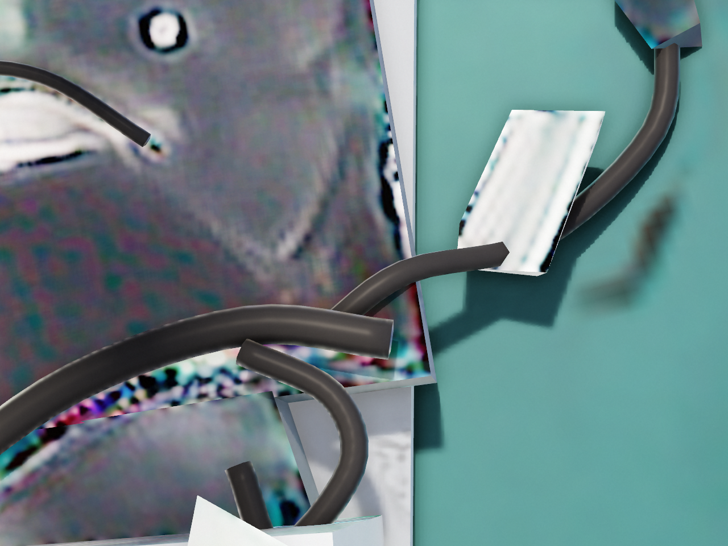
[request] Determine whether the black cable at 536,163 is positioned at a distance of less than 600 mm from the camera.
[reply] Yes.
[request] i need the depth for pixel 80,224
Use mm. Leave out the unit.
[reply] 433
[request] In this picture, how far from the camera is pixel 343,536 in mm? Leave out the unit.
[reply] 376
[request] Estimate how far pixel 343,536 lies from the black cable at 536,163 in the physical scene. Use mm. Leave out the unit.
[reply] 101
